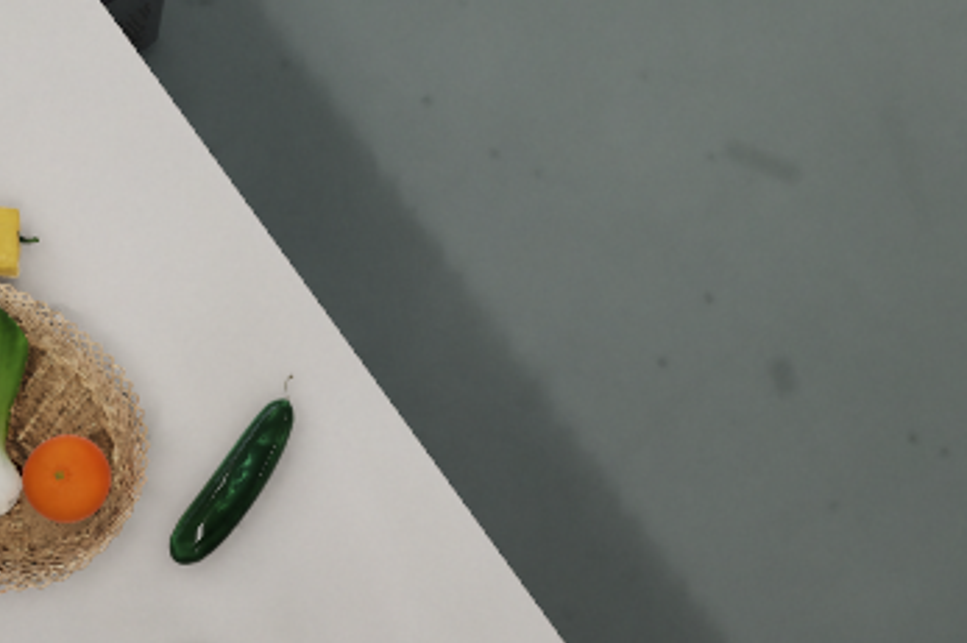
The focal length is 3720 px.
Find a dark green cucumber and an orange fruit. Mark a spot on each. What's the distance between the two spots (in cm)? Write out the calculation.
Dark green cucumber: at (215, 521), depth ≈ 329.0 cm
Orange fruit: at (62, 469), depth ≈ 325.2 cm
Offset in the image plane ≈ 14.2 cm
Depth offset = 329.0 - 325.2 = 3.8 cm
Distance = sqrt(offset in the image plane^2 + depth offset^2) = sqrt(14.2^2 + 3.8^2) = 14.7 cm
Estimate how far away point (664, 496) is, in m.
4.130
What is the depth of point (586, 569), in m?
4.101
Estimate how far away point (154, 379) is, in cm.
335.5
